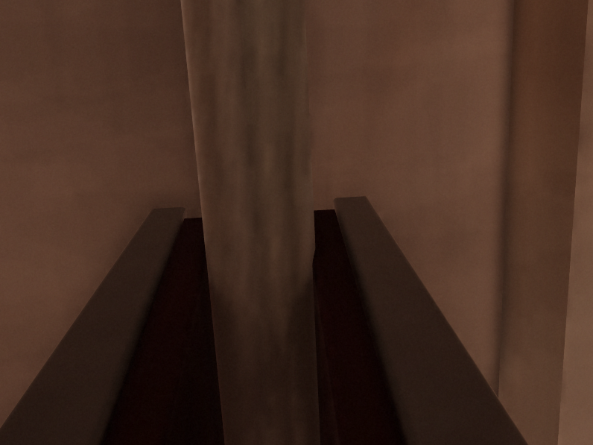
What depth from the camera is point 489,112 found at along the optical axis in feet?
0.40

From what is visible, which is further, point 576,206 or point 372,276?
point 576,206

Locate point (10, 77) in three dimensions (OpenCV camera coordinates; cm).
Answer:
(-3.5, -1.8, 9.0)

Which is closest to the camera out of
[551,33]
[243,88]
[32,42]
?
[243,88]

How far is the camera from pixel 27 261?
97 mm

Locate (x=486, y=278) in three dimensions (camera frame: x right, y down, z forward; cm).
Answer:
(3.4, 1.0, 13.1)

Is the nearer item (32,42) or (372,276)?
(372,276)

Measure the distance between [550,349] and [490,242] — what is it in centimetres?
2.1

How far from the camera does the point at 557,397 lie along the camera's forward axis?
125mm

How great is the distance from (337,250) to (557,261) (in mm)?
70

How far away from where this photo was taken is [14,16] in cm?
8.9

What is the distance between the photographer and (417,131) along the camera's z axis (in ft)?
0.38

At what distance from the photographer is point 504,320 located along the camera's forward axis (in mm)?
134

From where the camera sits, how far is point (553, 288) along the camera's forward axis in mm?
121

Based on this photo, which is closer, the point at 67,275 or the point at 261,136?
the point at 261,136

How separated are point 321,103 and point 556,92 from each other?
0.122 ft

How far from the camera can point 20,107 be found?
92 mm

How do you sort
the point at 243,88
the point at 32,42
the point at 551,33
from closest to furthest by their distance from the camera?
the point at 243,88 → the point at 32,42 → the point at 551,33

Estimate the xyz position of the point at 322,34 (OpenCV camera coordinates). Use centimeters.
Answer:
(0.4, -2.7, 10.5)

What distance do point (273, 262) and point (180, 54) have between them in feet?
0.17

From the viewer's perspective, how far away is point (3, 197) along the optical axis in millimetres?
94

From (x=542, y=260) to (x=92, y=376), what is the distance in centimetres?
9.6
